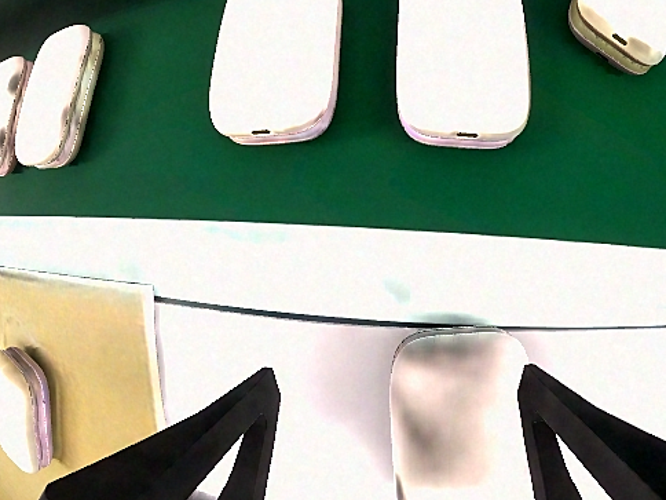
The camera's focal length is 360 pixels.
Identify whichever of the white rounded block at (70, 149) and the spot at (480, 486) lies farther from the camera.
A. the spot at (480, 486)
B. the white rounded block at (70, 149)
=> B
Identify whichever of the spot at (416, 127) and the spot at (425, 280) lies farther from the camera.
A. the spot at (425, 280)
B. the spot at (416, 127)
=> A
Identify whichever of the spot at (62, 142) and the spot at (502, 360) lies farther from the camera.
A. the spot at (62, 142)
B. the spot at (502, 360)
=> A
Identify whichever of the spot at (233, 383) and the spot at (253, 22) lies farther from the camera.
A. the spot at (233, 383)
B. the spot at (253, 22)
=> A
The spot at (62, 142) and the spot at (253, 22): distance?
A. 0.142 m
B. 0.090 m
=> A
